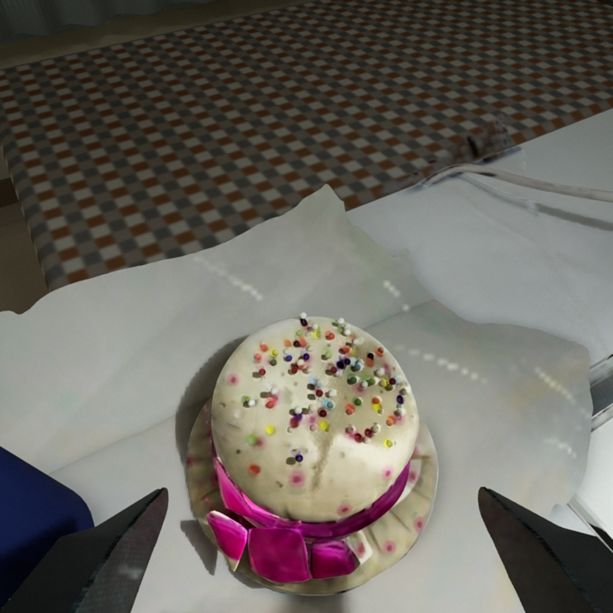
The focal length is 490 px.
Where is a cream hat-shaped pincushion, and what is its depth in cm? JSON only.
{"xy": [319, 458], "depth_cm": 18.0}
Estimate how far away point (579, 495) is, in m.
0.266
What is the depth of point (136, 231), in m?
0.424
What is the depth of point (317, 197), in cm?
33.8
